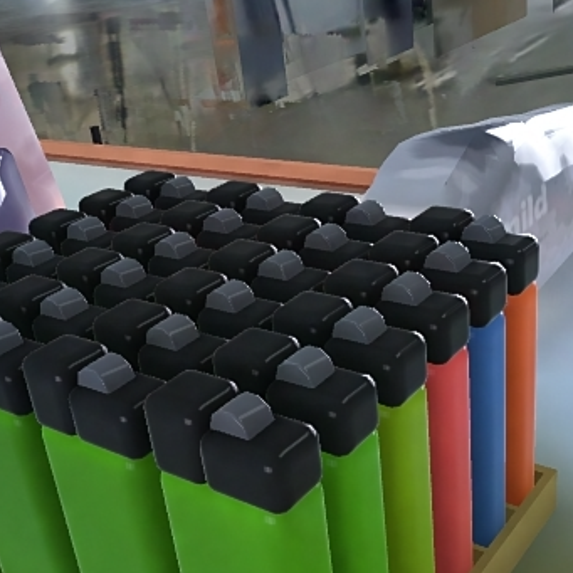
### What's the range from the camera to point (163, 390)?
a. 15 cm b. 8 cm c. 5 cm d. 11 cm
d

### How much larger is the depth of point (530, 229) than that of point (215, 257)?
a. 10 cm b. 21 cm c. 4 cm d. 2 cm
a

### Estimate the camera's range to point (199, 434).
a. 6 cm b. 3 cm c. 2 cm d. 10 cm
d

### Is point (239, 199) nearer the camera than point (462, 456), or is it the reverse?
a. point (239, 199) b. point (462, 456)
b

